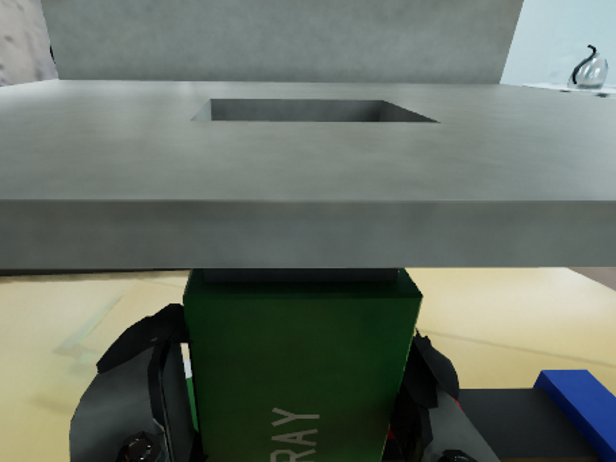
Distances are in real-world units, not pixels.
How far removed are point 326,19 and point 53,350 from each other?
0.317 m

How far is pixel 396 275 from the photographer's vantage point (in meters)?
0.095

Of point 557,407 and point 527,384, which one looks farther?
point 527,384

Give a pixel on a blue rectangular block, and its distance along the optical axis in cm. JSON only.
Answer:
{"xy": [613, 423], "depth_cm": 15.5}

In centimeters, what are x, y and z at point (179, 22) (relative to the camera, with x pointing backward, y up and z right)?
(-14.6, 8.9, -5.6)

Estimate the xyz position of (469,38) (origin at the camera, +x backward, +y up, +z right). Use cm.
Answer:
(-16.8, 8.5, 6.9)

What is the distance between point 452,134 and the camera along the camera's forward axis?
0.067 metres

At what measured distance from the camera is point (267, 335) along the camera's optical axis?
0.299 feet

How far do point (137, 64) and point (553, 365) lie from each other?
37.2cm

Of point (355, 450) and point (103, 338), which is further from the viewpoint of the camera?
point (103, 338)

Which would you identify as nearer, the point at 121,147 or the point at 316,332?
the point at 121,147

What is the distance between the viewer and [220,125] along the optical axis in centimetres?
6.7

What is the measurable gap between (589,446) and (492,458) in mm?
91

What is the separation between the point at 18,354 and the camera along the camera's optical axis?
0.868 feet

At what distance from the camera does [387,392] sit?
10.6 centimetres

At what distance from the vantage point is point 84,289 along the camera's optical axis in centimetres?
34.7

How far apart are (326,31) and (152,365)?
14.9 cm

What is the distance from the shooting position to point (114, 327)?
0.304 meters
